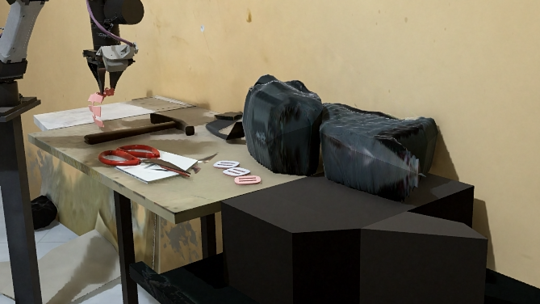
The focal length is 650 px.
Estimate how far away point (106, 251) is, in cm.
226.7
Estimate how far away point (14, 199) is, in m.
1.74
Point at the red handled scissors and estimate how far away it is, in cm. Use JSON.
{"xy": [167, 166], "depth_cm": 115.2}
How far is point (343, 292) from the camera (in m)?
0.92
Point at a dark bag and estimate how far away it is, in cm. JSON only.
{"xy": [295, 150], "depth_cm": 111.3}
